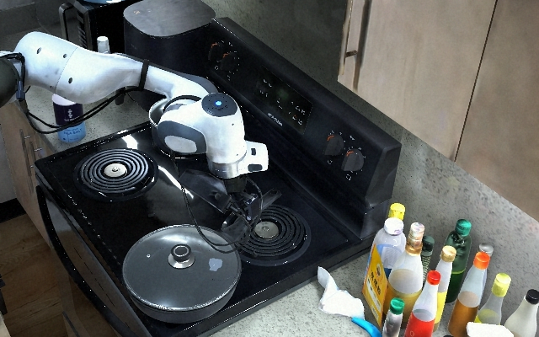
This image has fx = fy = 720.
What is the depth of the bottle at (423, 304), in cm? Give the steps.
Actual span ≈ 4.7 cm
Endpoints: (415, 302), (436, 308)
Span in pixels = √((436 − 415)² + (308 − 302)²) = 22 px
Distance from the camera = focal length × actual span / span in pixels = 720 × 4.7 / 22 = 153.8 cm
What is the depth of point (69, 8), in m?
2.34
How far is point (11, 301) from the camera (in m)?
2.80
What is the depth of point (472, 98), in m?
1.13
